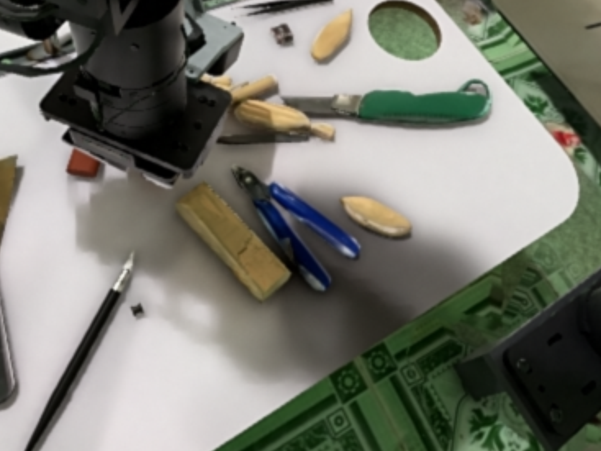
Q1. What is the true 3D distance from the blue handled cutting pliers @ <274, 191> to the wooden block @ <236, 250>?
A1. Approximately 65 millimetres

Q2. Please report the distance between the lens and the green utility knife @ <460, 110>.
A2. Approximately 523 millimetres

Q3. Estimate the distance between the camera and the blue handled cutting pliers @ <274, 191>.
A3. Approximately 468 millimetres

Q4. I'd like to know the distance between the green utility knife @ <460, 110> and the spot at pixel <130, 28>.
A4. Approximately 349 millimetres

